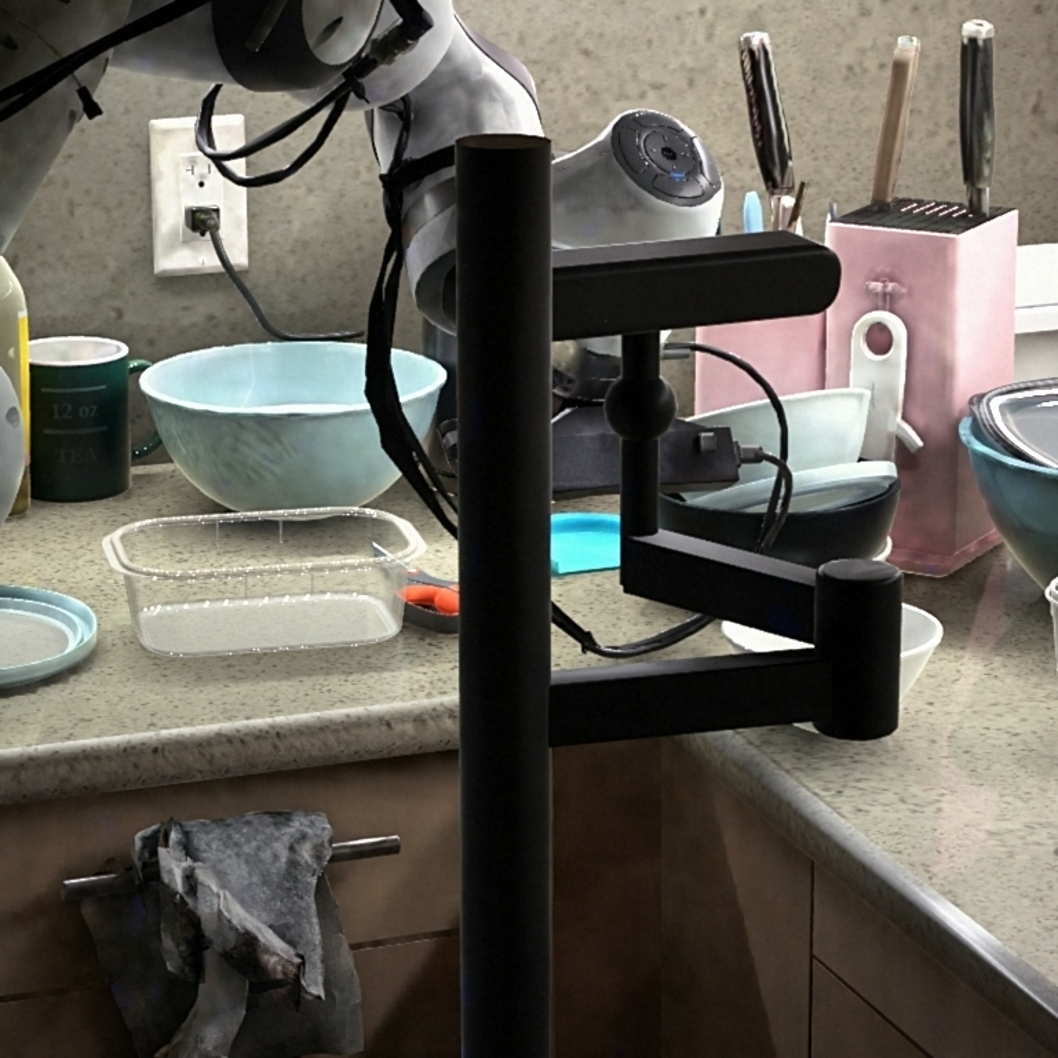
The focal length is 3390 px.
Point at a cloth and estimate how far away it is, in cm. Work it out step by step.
Location: (285, 970)
Edge pixels: (96, 948), (342, 930)
Span in pixels = √((342 − 96)² + (948 − 930)²) = 247 px
True span ≈ 14.9 cm
Depth = focal length × true span / span in pixels = 3390 × 14.9 / 247 = 204.5 cm
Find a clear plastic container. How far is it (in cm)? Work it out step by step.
Location: (243, 565)
Edge pixels: (125, 590), (407, 572)
Span in pixels = √((407 − 125)² + (590 − 572)²) = 283 px
True span ≈ 17.6 cm
Depth = focal length × true span / span in pixels = 3390 × 17.6 / 283 = 210.8 cm
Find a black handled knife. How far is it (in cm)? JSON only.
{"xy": [758, 83], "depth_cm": 239.9}
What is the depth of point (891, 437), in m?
2.275
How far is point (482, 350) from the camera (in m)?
1.230
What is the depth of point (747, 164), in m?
2.674
